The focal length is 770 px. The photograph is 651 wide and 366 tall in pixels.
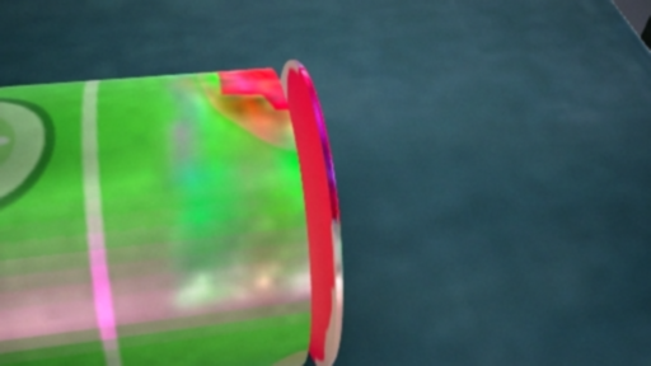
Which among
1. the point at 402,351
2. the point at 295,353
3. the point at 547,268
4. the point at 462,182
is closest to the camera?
the point at 295,353

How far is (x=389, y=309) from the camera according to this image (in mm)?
201

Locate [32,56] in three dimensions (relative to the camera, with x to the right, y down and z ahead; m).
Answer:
(-0.101, -0.044, 0.263)

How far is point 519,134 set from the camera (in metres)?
0.254

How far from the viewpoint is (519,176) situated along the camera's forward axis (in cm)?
24.0

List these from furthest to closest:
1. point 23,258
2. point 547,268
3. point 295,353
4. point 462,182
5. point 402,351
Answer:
point 462,182, point 547,268, point 402,351, point 295,353, point 23,258

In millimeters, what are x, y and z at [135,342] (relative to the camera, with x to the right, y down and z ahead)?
(-35, 29, 141)

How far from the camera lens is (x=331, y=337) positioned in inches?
6.05

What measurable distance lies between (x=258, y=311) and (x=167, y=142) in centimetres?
3.6

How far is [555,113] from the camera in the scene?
263mm

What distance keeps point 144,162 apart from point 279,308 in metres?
0.037

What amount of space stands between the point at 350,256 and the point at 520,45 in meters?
0.126

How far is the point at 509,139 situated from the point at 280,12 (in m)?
0.102

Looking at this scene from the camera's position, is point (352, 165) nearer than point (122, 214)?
No

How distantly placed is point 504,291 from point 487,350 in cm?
2.0

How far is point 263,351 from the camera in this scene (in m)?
0.151

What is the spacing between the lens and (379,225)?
0.221 m

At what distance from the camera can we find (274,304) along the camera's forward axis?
0.143 metres

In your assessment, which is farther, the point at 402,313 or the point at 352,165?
the point at 352,165

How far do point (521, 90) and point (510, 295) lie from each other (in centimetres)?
9.2

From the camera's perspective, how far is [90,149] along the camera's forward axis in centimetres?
13.9

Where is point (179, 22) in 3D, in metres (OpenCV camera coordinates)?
(-0.054, -0.060, 0.284)

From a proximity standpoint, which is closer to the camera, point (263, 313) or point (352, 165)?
point (263, 313)
